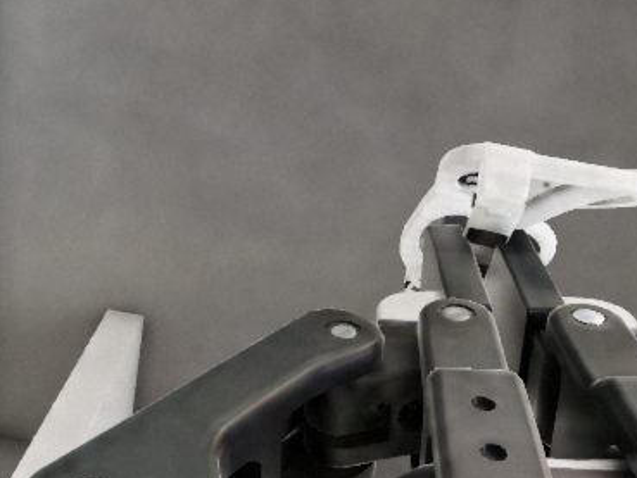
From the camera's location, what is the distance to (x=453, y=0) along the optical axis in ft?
1.223

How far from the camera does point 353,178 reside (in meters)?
0.408

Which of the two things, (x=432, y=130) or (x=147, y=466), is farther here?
(x=432, y=130)

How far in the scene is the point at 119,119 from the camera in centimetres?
40.0

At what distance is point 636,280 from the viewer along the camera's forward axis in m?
0.424

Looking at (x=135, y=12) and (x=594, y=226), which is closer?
(x=135, y=12)

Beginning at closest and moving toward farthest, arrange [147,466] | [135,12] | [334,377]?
[147,466] → [334,377] → [135,12]

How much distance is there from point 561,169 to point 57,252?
338mm

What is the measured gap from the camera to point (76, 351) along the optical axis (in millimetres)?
454

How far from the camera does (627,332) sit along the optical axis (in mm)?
121

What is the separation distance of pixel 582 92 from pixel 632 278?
0.343ft

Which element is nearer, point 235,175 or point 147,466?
point 147,466

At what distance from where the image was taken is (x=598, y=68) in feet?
1.255

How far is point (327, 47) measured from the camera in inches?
15.07

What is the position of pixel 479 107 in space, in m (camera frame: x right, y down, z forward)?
(0.078, -0.064, 0.392)

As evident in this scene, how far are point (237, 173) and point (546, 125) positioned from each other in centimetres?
15.4

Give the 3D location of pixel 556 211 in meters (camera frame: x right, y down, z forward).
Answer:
(0.049, -0.006, 0.168)

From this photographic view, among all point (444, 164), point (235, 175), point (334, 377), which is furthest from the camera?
point (235, 175)

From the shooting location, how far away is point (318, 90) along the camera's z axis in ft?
1.283

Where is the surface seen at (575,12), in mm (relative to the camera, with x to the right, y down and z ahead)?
(118, -104, 373)

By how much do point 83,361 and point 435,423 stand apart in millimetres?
328

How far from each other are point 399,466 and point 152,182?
221mm

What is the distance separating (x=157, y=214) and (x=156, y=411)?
0.327 metres
